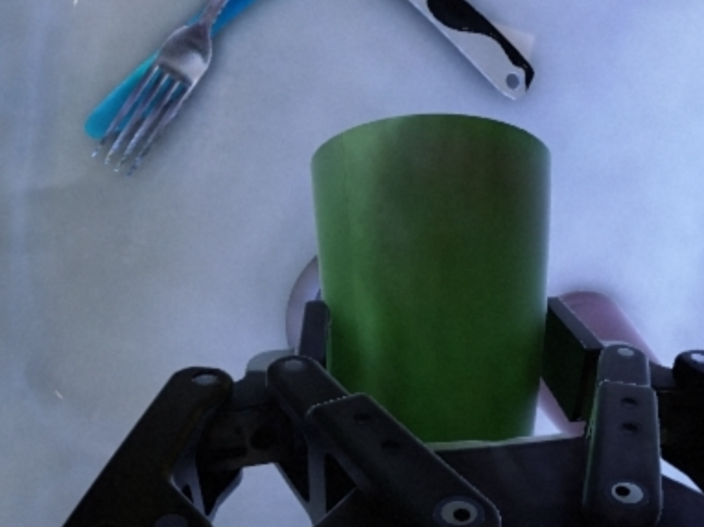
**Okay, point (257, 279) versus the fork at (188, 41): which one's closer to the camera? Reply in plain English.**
The fork at (188, 41), it seems.

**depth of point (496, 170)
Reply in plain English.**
The depth is 0.139 meters.

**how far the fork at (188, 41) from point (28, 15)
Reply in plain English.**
About 0.083 meters apart.

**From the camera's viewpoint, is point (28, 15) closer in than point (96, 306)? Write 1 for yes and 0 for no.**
1

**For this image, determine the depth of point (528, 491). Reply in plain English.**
About 0.083 meters from the camera.

